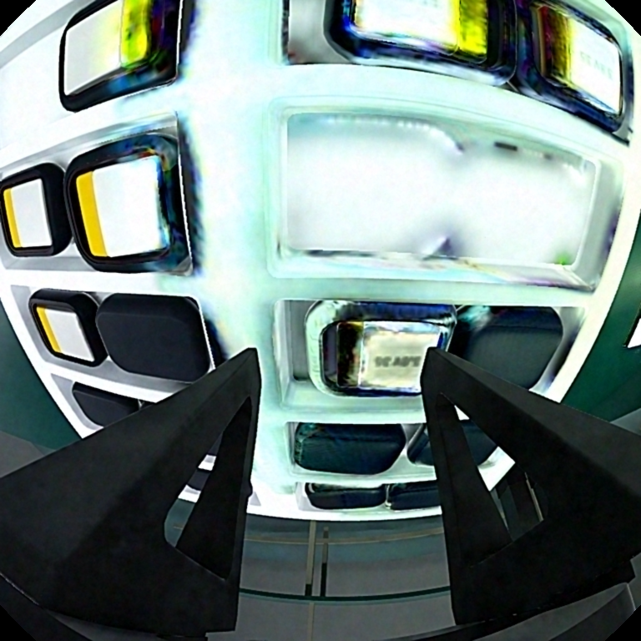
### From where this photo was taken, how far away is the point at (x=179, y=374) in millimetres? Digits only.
106

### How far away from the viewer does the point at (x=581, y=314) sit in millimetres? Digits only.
83

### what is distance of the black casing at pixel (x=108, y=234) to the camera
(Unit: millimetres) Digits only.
73

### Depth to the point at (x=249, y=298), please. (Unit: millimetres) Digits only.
86

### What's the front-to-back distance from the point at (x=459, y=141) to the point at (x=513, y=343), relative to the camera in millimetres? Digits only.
21

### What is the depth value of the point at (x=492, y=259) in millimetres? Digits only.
87

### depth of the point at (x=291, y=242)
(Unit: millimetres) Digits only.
89

